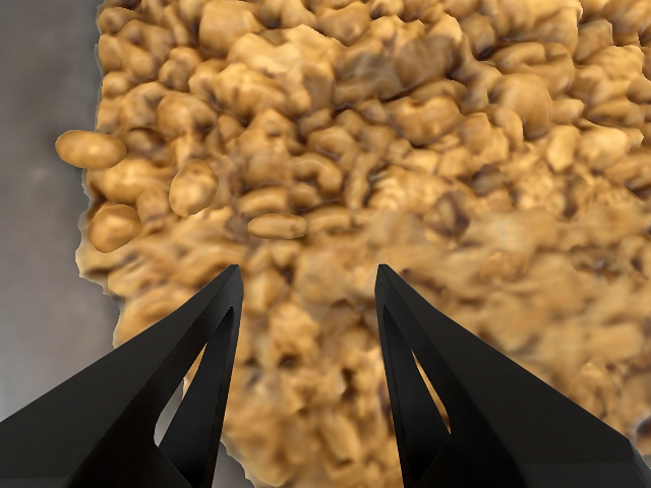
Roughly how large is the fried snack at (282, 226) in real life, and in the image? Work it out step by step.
Actual span ~ 3.4 cm
Endpoints: (248, 226), (308, 226)
Span in pixels = 308 - 248 = 60 px
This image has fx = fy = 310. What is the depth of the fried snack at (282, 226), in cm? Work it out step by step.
Distance = focal length * actual span / span in pixels = 310 * 3.4 / 60 = 17.6 cm
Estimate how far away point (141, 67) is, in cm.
19.6
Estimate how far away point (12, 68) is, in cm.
17.3
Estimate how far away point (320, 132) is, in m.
0.187
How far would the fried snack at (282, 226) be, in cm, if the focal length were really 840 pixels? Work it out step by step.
Distance = focal length * actual span / span in pixels = 840 * 3.4 / 60 = 47.6 cm
